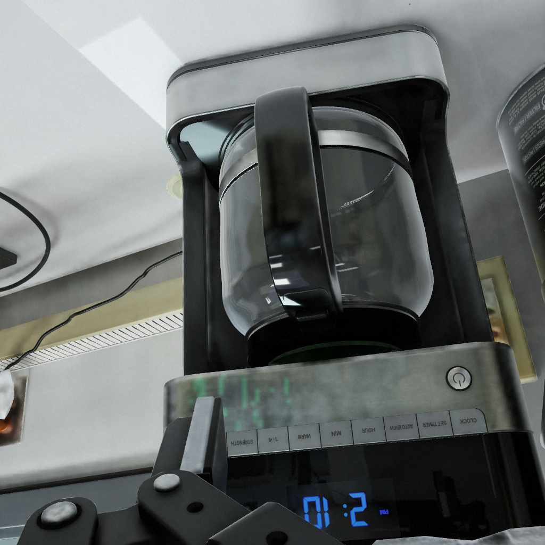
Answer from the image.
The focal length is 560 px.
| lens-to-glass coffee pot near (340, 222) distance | 33.9 centimeters. |
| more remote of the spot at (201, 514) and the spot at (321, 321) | The spot at (321, 321). |
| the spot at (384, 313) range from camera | 33.8 centimeters. |
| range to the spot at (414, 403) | 28.3 centimeters. |
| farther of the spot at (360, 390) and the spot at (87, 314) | The spot at (87, 314). |
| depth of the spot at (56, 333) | 91.2 centimeters. |
